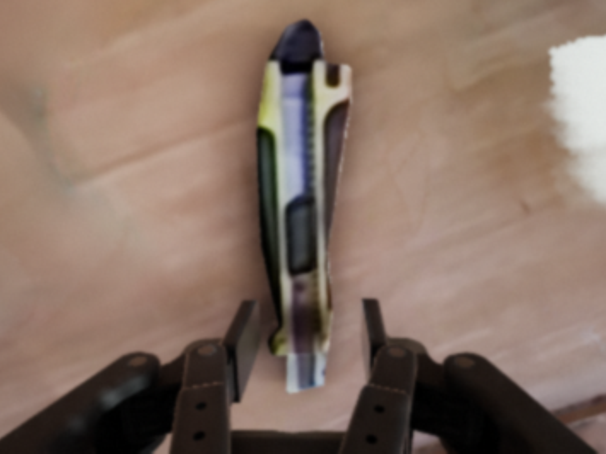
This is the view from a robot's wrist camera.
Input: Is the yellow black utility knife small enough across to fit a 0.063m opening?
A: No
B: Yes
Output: B
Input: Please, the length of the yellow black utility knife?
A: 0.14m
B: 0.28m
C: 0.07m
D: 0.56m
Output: A
